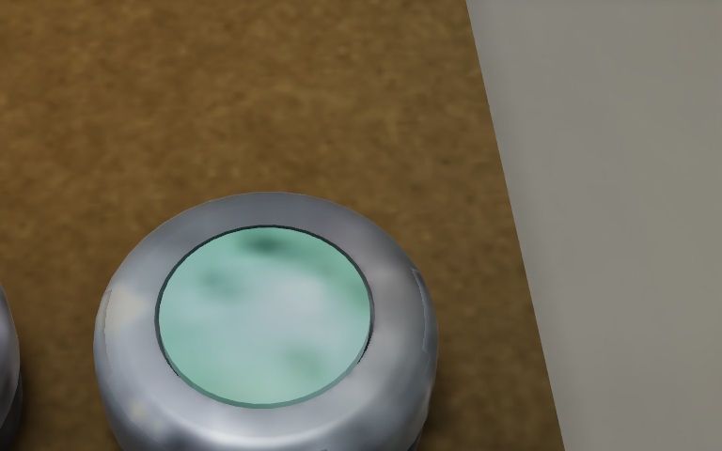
Q1. the point at (105, 256) vs the point at (264, 420), which is further away
A1. The point at (105, 256).

Q2. In terms of depth, which comes first from the camera: the point at (255, 116) or the point at (622, 53)?
A2. The point at (255, 116).

Q3. Need to know the nearer one: the point at (700, 149) or the point at (46, 286).
A3. The point at (46, 286).

Q4. Let me know whether the point at (488, 109) is farther from the camera than 900 mm. Yes or no?
A4. No.

